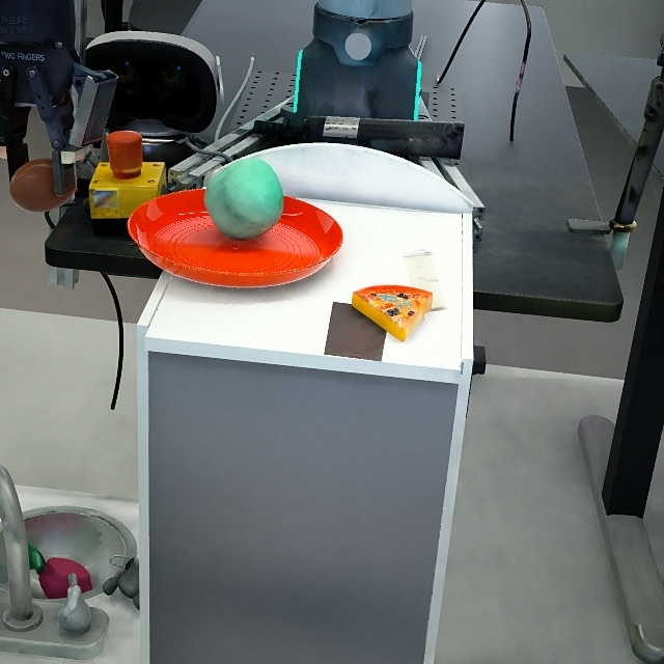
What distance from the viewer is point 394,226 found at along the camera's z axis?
120.1 cm

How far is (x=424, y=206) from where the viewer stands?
1.24 meters

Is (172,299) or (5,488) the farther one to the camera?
(5,488)

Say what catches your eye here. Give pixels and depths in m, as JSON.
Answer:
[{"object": "emergency stop button", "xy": [109, 218], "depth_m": 1.390}, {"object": "pizza slice", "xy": [395, 307], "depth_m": 1.023}, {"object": "brown oval toy", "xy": [35, 188], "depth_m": 1.062}, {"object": "black cylinder", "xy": [400, 139], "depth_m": 1.517}, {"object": "green toy", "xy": [255, 199], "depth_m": 1.105}, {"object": "grey toy animal", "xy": [125, 585], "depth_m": 1.276}]

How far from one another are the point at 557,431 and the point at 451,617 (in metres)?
0.60

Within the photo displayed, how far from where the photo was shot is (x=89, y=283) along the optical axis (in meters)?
2.88

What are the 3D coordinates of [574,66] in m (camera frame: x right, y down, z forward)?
(0.387, -0.423, 2.113)

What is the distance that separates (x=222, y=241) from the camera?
1134 millimetres

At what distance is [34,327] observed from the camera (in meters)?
2.69

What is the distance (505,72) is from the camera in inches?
80.14

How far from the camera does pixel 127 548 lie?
4.466 ft

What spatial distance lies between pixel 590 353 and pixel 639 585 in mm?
810

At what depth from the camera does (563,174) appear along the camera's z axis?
1658 millimetres

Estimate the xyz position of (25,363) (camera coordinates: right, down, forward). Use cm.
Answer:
(-59.2, 6.1, 255.6)

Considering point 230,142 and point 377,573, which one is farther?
point 230,142

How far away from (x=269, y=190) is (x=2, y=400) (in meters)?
1.45

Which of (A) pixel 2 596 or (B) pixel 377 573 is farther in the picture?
(A) pixel 2 596

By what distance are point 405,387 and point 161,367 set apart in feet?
0.62
